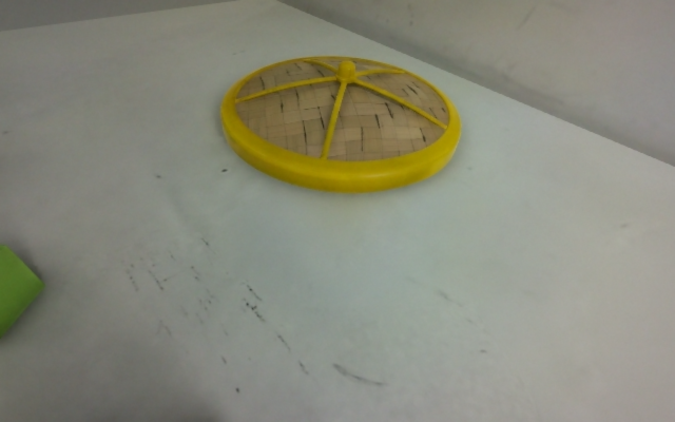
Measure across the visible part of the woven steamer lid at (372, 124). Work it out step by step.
True size ≈ 20.3 cm
Opposite edges: (222, 124), (460, 124)
Apparent size = 460 − 222 = 238 px
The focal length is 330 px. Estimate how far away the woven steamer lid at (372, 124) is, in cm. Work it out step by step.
Depth = focal length × true size / apparent size = 330 × 20.3 / 238 = 28.1 cm
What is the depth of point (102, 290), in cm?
17.6
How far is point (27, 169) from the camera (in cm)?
23.8
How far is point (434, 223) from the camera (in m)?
0.230
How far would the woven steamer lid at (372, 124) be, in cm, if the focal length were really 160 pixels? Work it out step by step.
Depth = focal length × true size / apparent size = 160 × 20.3 / 238 = 13.6 cm
